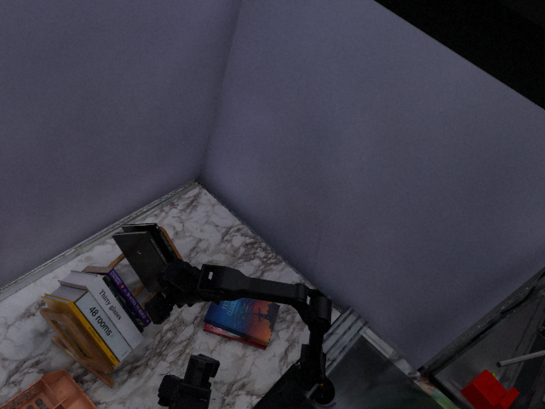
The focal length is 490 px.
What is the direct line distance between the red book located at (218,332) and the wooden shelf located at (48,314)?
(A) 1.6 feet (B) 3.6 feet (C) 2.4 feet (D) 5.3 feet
A
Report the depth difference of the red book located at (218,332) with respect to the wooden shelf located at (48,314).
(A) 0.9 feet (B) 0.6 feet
A
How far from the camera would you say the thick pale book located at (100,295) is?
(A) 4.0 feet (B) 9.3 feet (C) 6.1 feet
A
